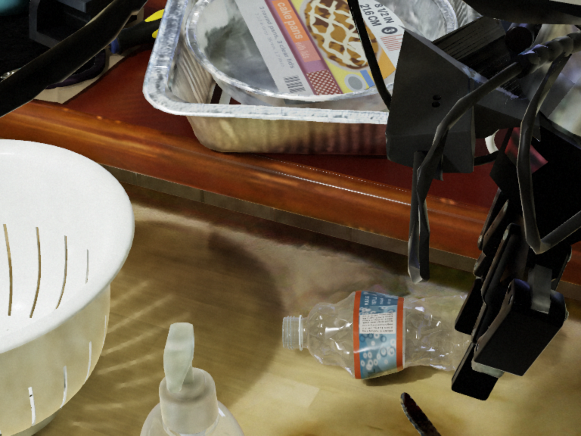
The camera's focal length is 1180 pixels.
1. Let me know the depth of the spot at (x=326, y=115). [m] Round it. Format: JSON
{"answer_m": 0.87}
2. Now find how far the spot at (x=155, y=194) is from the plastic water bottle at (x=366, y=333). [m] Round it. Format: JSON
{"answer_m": 0.33}
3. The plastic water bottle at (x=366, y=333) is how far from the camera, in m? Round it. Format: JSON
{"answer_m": 0.93}
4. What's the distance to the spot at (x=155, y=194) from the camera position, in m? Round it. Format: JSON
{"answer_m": 1.17}
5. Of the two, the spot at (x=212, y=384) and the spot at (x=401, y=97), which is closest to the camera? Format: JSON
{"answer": "spot at (x=401, y=97)"}
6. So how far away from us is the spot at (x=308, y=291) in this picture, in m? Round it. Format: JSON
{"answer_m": 1.04}
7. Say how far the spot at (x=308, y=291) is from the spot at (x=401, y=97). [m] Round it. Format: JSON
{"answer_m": 0.52}
